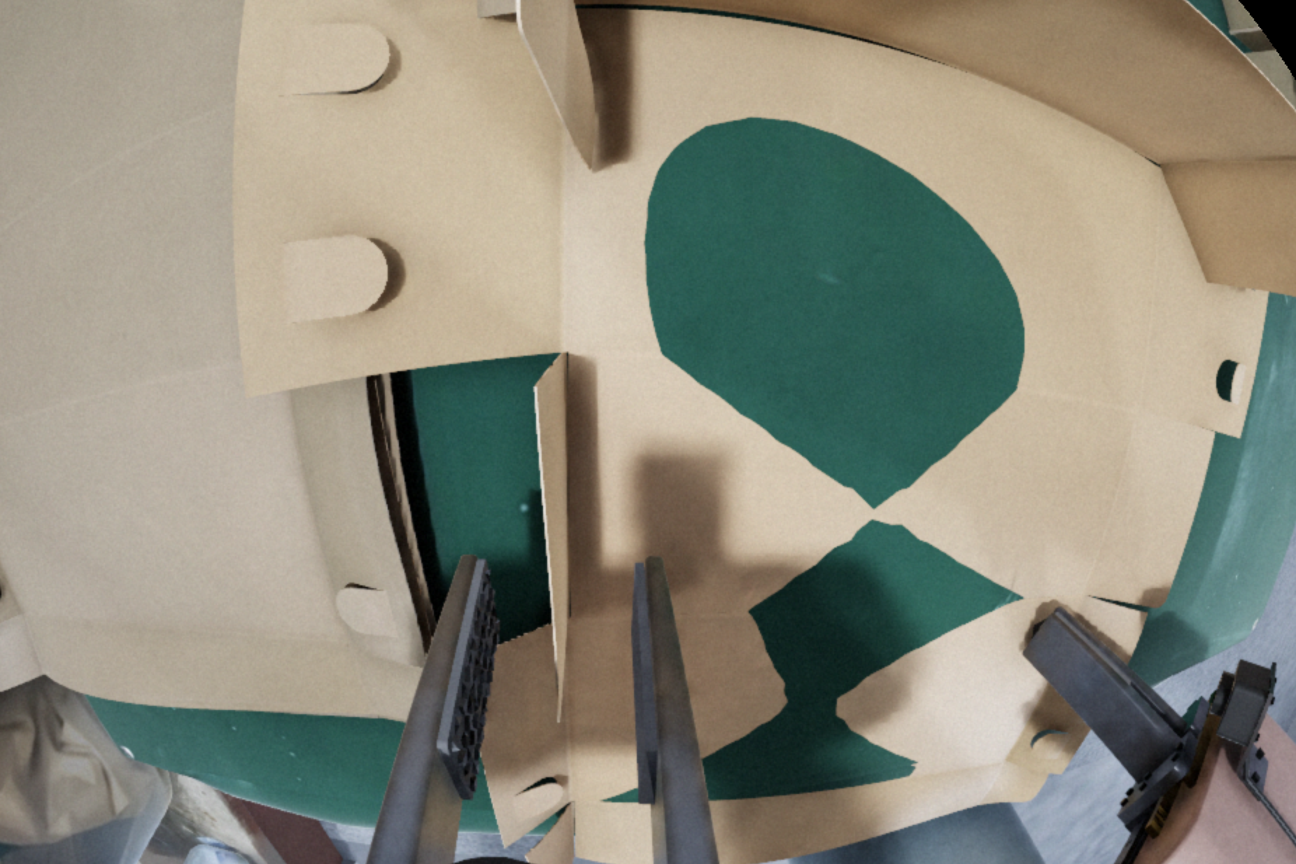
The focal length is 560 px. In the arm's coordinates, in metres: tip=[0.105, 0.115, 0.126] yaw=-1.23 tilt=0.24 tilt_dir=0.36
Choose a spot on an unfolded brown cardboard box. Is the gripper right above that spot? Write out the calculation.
Unfolded brown cardboard box: at (1123, 251)
Spot straight below the gripper: (572, 520)
Error right in the image ≈ 0.210 m
Error up in the image ≈ 0.111 m
Image right, in the arm's axes = (cos(yaw), sin(yaw)) = (cos(-1.23), sin(-1.23)) = (0.334, -0.942)
Image up, in the arm's axes = (-sin(yaw), cos(yaw)) = (0.942, 0.334)
Move = error right × image right + error up × image up = 0.210 × (0.334, -0.942) + 0.111 × (0.942, 0.334) = (0.175, -0.161) m
New position = tip + move = (0.105, 0.115) + (0.175, -0.161) = (0.280, -0.046) m
Length of the move = √(0.175² + (-0.161)²) = 0.238 m
Lined up (within 0.02 m)? 0.238 ≥ 0.02, so no
